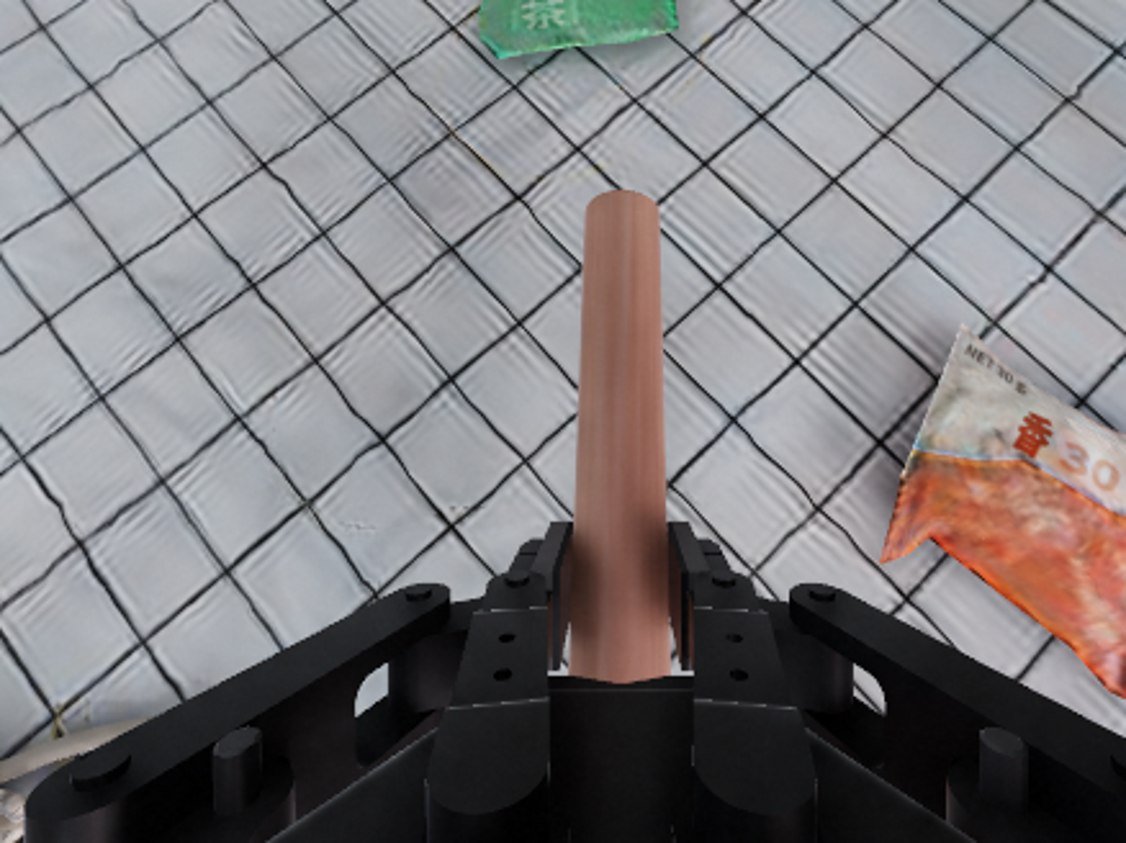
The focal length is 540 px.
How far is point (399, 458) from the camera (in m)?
0.224
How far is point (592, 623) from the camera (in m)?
0.131
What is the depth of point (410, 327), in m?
0.237
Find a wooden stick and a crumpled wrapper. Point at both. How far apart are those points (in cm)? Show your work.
Wooden stick: pixel (625, 651), depth ≈ 12.7 cm
Crumpled wrapper: pixel (1037, 479), depth ≈ 18.9 cm
Gap across the image ≈ 14.8 cm
Depth gap = 18.9 - 12.7 = 6.2 cm
Distance = √(gap across the image² + depth gap²) = √(14.8² + 6.2²) = 16.0 cm
